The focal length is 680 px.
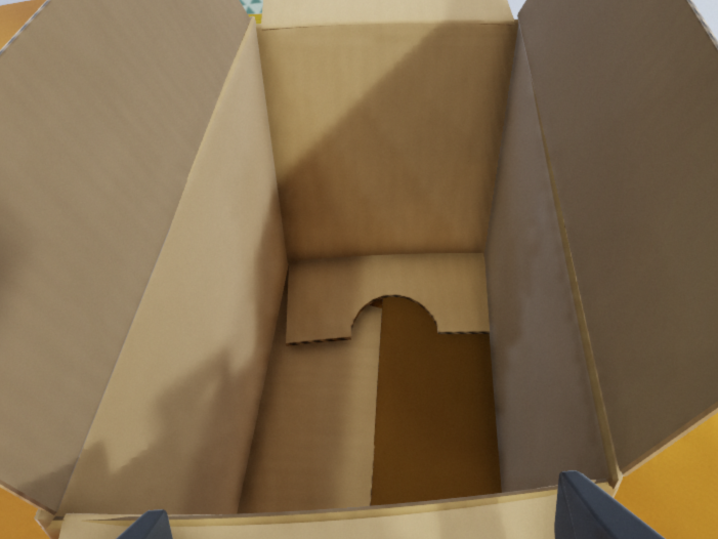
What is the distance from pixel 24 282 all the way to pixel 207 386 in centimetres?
9.6

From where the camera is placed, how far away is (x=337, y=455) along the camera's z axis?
28.6cm

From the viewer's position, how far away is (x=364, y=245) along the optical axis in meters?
0.36

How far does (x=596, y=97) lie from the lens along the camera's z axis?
0.602ft

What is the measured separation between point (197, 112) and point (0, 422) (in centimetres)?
11.7

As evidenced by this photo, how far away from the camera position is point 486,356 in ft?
1.04

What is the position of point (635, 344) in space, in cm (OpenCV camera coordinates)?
(5.6, 1.5, 13.6)

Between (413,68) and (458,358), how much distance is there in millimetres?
133

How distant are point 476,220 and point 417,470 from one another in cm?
13.2

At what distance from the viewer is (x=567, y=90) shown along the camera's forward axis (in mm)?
202

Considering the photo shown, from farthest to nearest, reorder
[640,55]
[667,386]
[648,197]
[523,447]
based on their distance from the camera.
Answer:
[523,447] > [640,55] > [648,197] > [667,386]

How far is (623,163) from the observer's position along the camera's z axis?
0.526 ft

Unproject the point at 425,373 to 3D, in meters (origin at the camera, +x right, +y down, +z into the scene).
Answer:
(0.031, 0.048, 0.313)

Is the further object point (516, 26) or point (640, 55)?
point (516, 26)

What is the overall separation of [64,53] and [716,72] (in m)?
0.15

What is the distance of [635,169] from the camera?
6.09 inches

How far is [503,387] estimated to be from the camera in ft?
0.90

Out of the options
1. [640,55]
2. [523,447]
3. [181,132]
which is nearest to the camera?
[640,55]

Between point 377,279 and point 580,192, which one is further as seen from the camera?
point 377,279

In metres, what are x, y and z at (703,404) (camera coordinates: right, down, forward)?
(0.058, 0.023, 0.114)

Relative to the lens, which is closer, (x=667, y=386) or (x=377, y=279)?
(x=667, y=386)

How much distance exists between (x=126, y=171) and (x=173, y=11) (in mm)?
70

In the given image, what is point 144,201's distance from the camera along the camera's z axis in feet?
0.58
